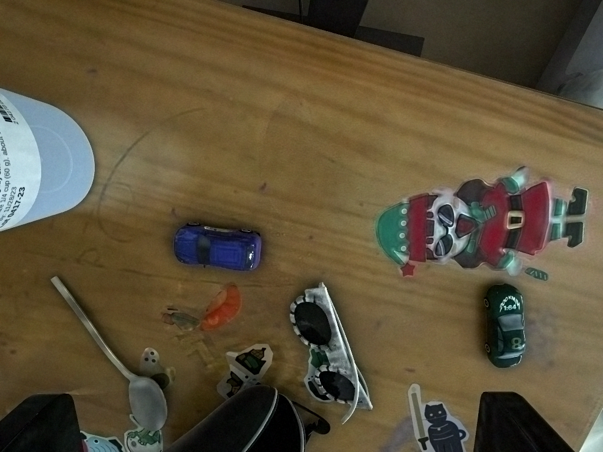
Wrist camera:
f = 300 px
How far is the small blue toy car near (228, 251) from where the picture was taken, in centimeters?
I'd say 22.8 centimeters.
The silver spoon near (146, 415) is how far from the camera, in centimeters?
Estimated at 27.3 centimeters.
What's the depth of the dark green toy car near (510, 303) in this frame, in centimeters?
About 24.2 centimeters.
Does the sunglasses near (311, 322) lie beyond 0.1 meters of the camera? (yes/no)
Yes.
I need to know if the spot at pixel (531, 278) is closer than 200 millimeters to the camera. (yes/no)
No.
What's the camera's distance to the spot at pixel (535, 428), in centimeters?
I'd estimate 5.2 centimeters.
